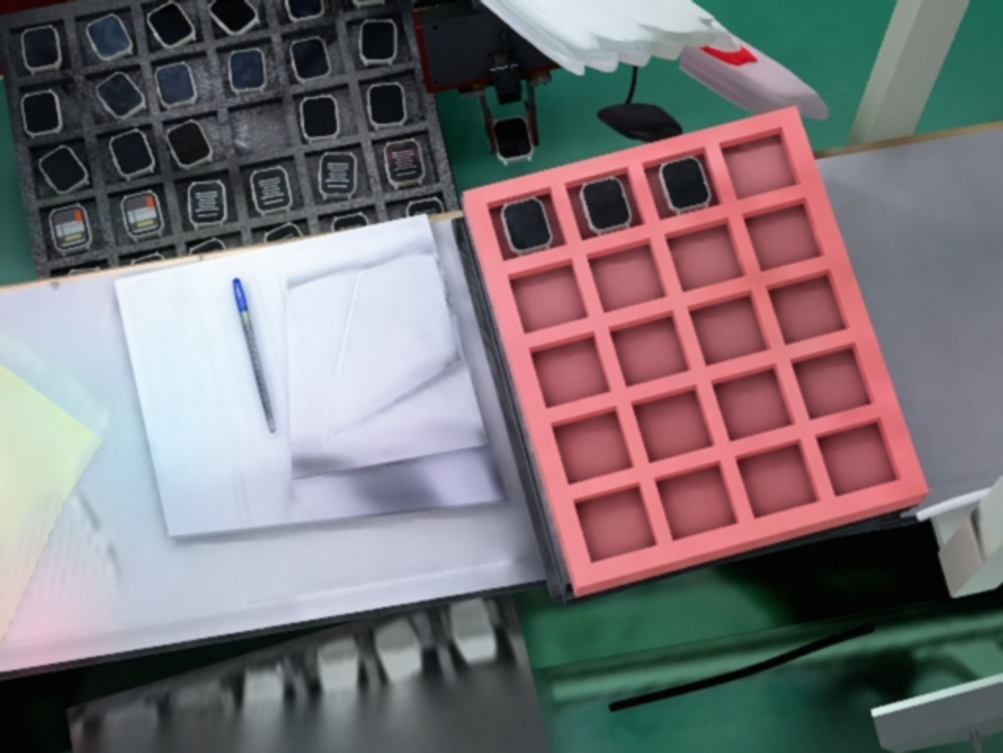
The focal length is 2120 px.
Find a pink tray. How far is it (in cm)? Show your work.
Location: (633, 429)
Edge pixels: (637, 146), (753, 548)
Apparent size = √((753 − 637)² + (548 − 146)²) = 418 px
Physical size ≈ 37.1 cm
Distance from the camera = focal length × physical size ÷ apparent size = 2120 × 37.1 ÷ 418 = 188.2 cm
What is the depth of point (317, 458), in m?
1.882
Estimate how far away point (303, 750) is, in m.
2.039
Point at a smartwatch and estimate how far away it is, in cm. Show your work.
Location: (506, 129)
Edge pixels: (508, 117), (516, 161)
Apparent size = √((516 − 508)² + (161 − 117)²) = 45 px
Physical size ≈ 4.9 cm
Distance from the camera = focal length × physical size ÷ apparent size = 2120 × 4.9 ÷ 45 = 230.8 cm
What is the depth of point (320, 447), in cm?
188.5
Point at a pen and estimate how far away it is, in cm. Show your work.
Location: (249, 342)
Edge pixels: (243, 310), (273, 432)
Apparent size = √((273 − 243)² + (432 − 310)²) = 126 px
Physical size ≈ 11.8 cm
Distance from the camera = focal length × physical size ÷ apparent size = 2120 × 11.8 ÷ 126 = 198.5 cm
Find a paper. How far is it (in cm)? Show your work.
Location: (395, 339)
Edge pixels: (339, 271), (390, 462)
Apparent size = √((390 − 339)² + (462 − 271)²) = 198 px
Physical size ≈ 18.6 cm
Distance from the camera = focal length × physical size ÷ apparent size = 2120 × 18.6 ÷ 198 = 199.2 cm
